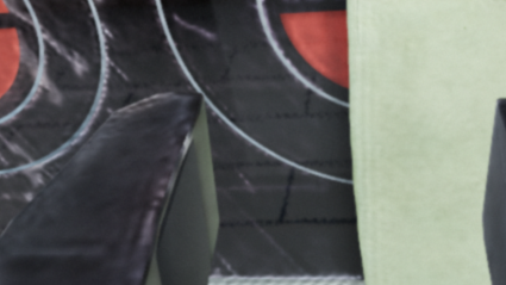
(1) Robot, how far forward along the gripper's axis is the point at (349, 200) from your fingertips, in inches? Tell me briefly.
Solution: Approx. 2.6 inches.
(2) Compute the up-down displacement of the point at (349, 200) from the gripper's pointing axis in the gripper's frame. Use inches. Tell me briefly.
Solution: Offset is 2.5 inches down.
